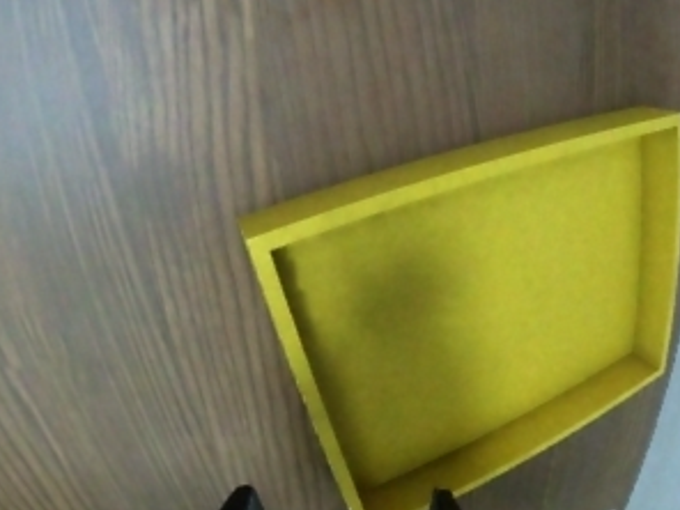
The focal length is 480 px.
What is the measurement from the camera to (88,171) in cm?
20.5

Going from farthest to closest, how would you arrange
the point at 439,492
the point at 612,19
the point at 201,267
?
the point at 612,19
the point at 201,267
the point at 439,492

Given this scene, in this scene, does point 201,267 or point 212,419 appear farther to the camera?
point 212,419

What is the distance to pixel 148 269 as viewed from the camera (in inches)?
8.98

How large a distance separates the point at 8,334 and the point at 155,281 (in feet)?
0.295

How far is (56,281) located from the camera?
214 millimetres

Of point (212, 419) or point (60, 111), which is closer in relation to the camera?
point (60, 111)

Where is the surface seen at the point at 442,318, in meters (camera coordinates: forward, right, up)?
(0.286, 0.062, -0.038)

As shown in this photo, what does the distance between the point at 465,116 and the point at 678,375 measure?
1.286 ft

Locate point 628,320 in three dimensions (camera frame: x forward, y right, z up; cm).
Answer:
(35.0, 24.2, -5.1)

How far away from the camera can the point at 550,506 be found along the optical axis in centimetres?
41.8

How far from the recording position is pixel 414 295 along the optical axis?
27.5cm

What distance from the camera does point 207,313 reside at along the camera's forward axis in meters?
0.245

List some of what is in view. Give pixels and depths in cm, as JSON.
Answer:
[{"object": "box", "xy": [501, 352], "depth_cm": 31.2}]

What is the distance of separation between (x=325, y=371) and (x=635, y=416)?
36.3cm

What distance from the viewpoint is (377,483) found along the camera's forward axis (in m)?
0.316

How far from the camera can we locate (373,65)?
0.757ft

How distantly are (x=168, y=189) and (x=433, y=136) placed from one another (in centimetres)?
14.0
